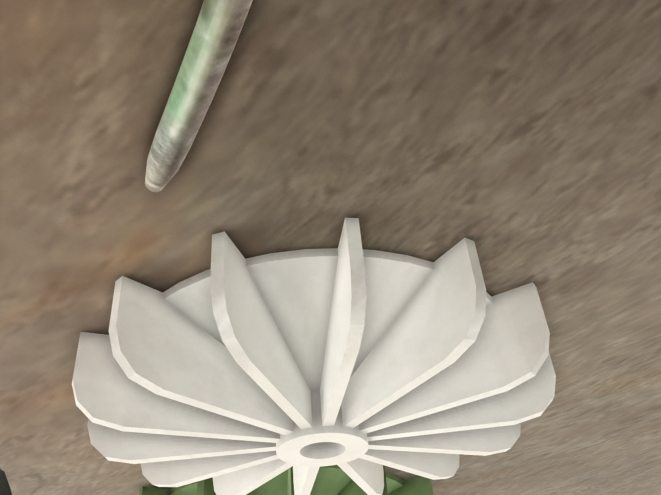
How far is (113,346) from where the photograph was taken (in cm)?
12.3

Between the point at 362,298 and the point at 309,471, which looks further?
the point at 309,471

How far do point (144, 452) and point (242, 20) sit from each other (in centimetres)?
10.5

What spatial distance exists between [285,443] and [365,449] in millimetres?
19

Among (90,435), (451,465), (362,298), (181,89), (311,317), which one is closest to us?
(181,89)

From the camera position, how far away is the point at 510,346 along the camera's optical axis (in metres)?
0.137

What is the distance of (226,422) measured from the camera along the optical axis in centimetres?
14.4

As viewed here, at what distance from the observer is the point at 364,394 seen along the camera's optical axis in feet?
0.459

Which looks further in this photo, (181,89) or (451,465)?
(451,465)

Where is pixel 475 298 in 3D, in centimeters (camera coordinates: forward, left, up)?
(12.0, -2.5, -0.9)

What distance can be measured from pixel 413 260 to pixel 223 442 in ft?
0.196

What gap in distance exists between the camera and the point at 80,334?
14.4 cm

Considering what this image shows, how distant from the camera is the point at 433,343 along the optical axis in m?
0.126

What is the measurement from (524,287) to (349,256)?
4.6cm

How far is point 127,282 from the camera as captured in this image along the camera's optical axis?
0.129m

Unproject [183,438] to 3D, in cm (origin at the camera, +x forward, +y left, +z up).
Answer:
(15.2, 3.2, -4.2)

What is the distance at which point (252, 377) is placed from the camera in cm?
12.3
